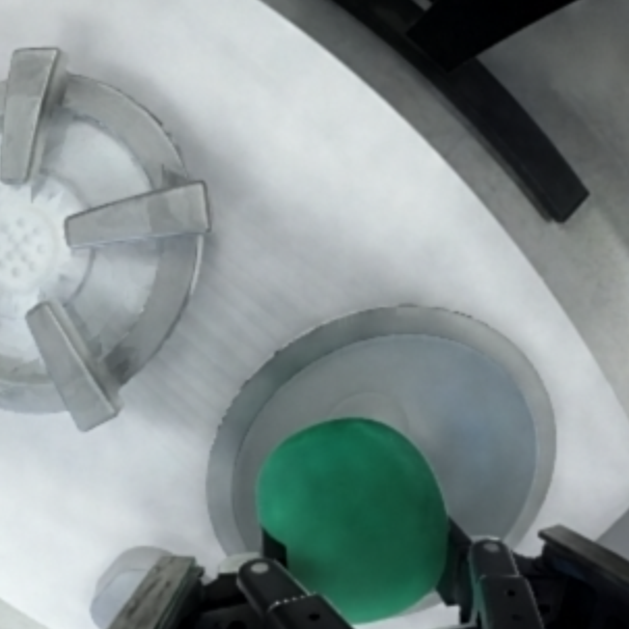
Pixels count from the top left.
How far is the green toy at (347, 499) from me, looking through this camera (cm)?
12.1 centimetres.

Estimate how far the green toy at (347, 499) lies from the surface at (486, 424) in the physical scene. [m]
0.142 metres.

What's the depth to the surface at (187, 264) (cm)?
16.3 centimetres.

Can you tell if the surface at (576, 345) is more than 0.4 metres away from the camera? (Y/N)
N.

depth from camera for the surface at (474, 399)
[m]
0.238 metres.

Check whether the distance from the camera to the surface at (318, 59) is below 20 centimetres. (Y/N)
Y.

